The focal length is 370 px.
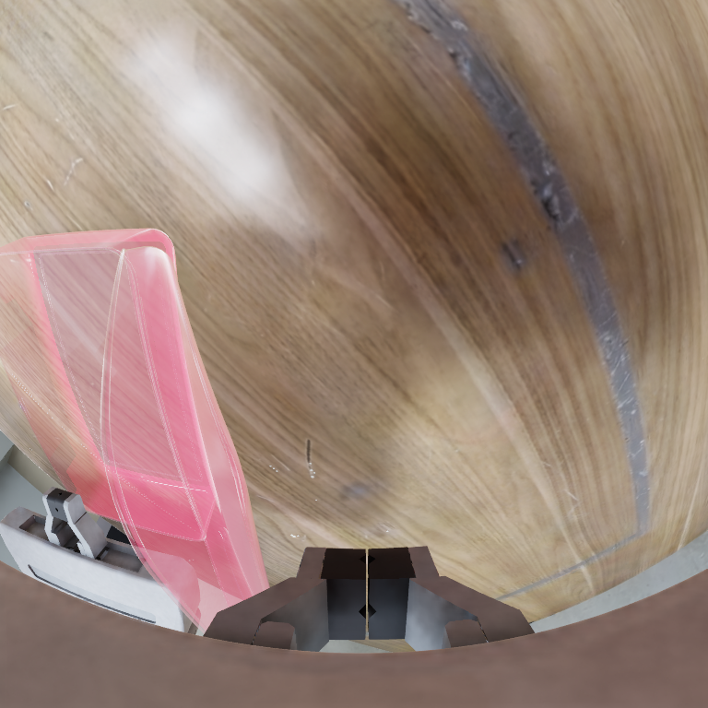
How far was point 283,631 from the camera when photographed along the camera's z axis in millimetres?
45

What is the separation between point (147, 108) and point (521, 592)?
0.592m

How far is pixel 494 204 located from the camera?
14.7 centimetres

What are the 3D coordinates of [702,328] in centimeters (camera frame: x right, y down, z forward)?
(24.3, -1.8, 17.4)

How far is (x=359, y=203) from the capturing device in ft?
0.489

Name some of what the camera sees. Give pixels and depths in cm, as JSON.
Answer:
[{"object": "pink container", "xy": [78, 356], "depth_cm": 19.1}]

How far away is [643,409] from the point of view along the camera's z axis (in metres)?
0.211

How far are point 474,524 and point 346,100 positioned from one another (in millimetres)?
308

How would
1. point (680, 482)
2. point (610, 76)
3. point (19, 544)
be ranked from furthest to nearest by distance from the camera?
point (680, 482) → point (19, 544) → point (610, 76)

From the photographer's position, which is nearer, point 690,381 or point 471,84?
point 471,84

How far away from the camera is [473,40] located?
0.353 ft

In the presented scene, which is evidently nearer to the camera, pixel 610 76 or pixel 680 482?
pixel 610 76

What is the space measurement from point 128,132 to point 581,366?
274 mm

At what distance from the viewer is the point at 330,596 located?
64mm

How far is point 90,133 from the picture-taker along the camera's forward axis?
124 mm

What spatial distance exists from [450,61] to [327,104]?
0.181ft

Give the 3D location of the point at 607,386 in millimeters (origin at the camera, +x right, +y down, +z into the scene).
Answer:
(166, 21, 200)

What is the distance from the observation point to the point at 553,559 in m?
0.329
